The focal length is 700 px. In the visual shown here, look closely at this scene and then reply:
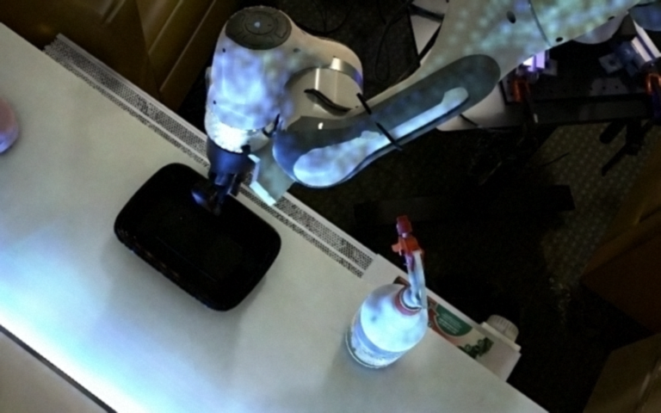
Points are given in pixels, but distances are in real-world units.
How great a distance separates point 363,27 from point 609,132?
0.969 m

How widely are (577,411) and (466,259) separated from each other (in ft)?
1.577

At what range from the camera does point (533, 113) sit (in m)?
1.204

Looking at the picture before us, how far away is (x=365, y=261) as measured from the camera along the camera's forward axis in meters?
1.256

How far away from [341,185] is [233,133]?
1.138 meters

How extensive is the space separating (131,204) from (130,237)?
0.161 ft

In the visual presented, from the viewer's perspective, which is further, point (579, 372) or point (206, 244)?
point (579, 372)

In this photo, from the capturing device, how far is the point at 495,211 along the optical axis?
1909 millimetres

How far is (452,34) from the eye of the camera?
0.700 meters

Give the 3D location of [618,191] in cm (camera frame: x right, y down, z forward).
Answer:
(84.6, -4.4, 206.7)

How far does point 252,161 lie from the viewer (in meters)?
0.919

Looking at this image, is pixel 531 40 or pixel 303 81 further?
pixel 303 81

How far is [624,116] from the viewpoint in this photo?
1276 millimetres

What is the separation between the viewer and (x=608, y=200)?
80.80 inches

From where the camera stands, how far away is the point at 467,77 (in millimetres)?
693

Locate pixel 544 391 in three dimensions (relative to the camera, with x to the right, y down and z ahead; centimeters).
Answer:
(55.4, 48.1, 182.2)

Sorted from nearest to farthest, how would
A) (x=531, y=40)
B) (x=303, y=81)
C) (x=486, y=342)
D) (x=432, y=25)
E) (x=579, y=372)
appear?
1. (x=531, y=40)
2. (x=303, y=81)
3. (x=486, y=342)
4. (x=432, y=25)
5. (x=579, y=372)

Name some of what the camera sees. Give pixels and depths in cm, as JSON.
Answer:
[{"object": "black tray", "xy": [174, 234], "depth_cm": 105.0}, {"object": "spray bottle", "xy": [380, 345], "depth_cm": 87.3}]
